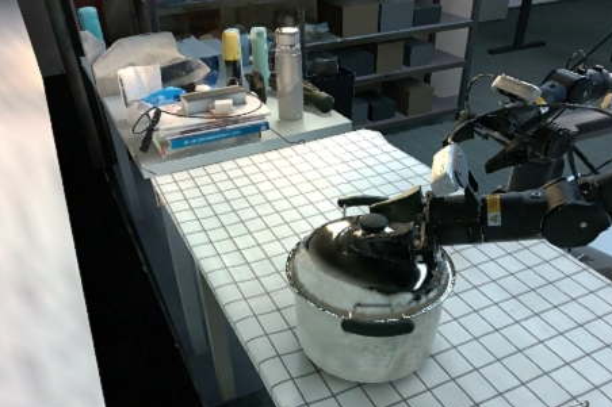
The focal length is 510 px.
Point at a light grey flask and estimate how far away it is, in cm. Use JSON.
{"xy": [289, 64], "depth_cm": 136.6}
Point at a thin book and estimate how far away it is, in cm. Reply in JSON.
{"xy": [211, 126], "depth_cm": 128.7}
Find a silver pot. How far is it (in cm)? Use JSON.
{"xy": [329, 342], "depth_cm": 65.6}
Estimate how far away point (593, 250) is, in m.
0.982
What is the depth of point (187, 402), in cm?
160.7
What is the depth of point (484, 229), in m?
0.581
